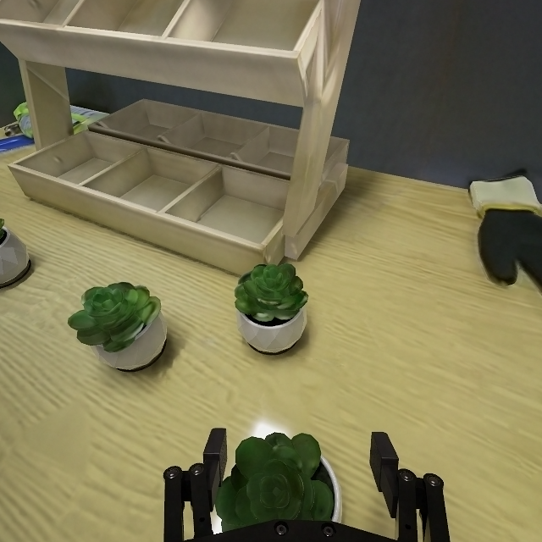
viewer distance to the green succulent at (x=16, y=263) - 36.9 cm
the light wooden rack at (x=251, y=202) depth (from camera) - 46.2 cm
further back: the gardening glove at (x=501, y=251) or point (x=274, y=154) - point (x=274, y=154)
